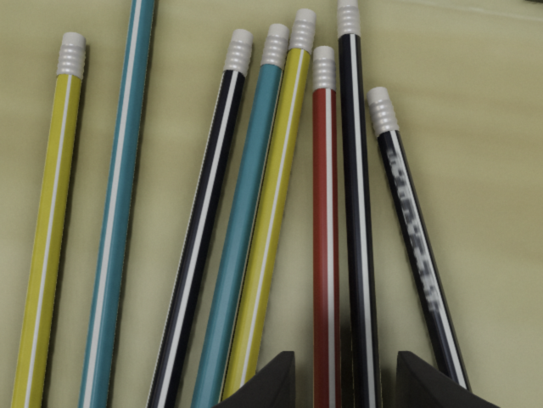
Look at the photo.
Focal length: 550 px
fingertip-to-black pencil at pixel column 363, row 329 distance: 2.4 centimeters
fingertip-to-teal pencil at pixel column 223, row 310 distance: 4.0 centimeters
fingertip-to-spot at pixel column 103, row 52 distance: 12.7 centimeters
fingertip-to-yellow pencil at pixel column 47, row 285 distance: 8.4 centimeters
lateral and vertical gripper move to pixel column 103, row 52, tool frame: left 7.5 centimeters and up 6.4 centimeters
